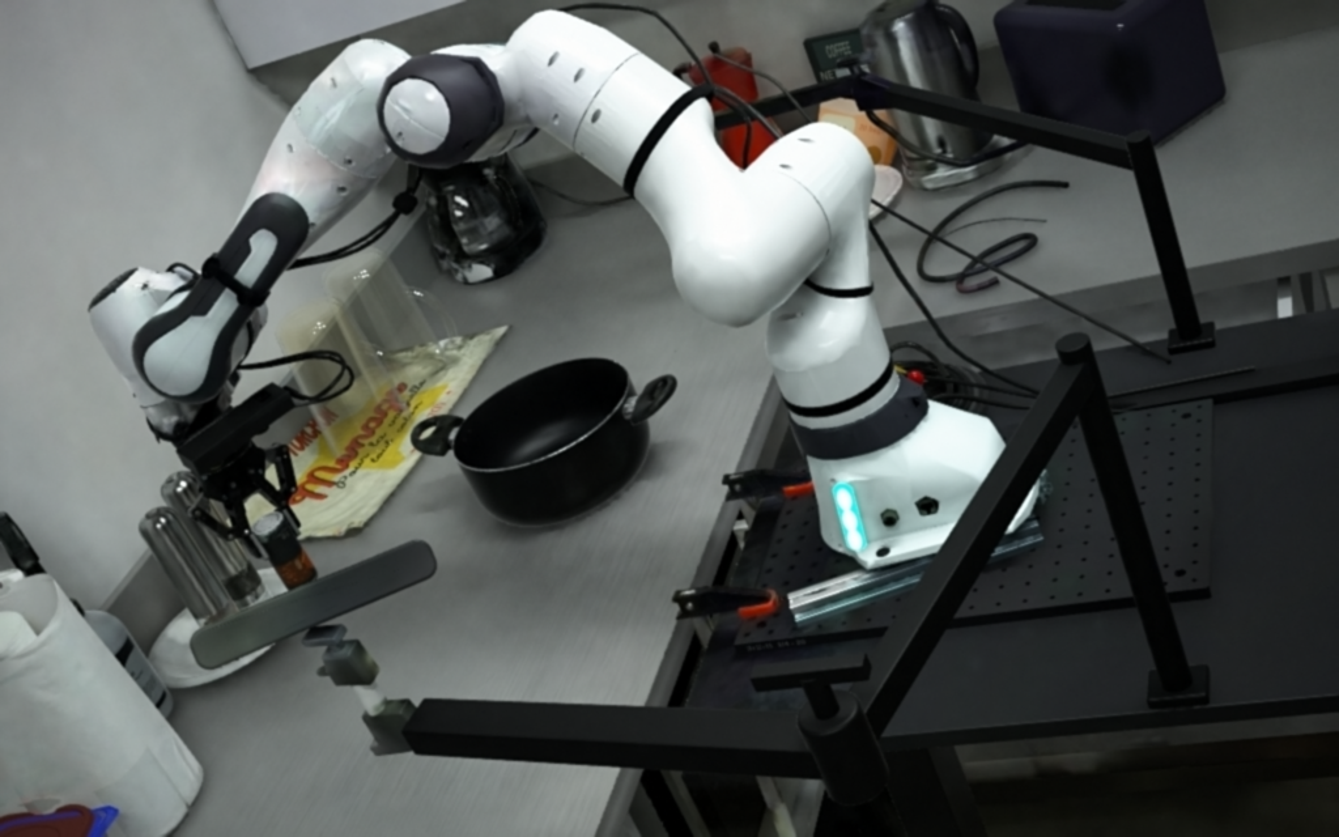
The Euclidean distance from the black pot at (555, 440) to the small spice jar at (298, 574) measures 0.46 metres.
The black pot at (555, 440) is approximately 0.28 metres in width.
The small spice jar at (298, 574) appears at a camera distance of 1.96 metres.
